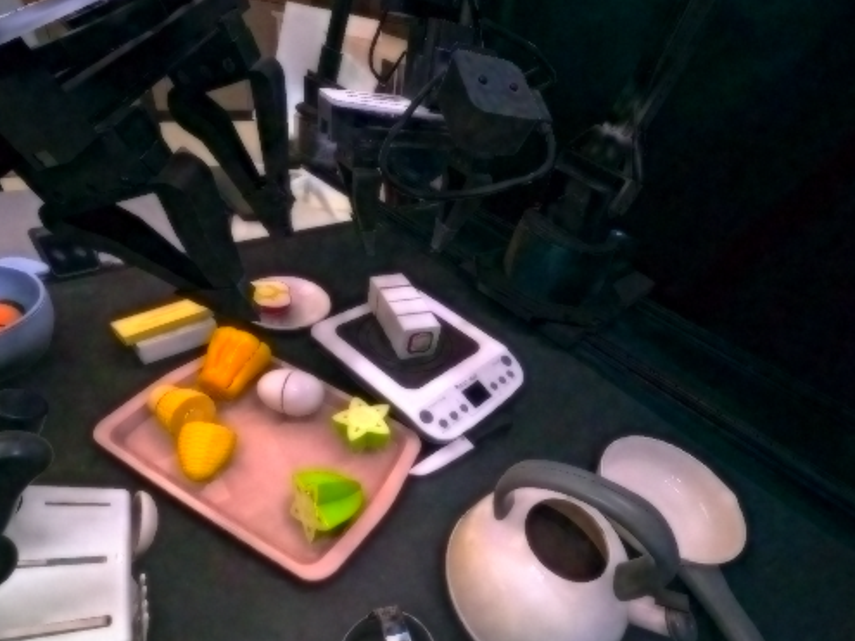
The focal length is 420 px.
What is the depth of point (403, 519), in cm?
31.9
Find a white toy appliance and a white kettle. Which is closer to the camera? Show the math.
White toy appliance: pixel (460, 387), depth ≈ 39.0 cm
White kettle: pixel (527, 583), depth ≈ 23.6 cm
Depths: 23.6 < 39.0
Closer: white kettle
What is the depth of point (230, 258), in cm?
16.2
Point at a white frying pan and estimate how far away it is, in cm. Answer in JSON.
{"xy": [700, 519], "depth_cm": 36.4}
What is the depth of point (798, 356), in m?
0.536
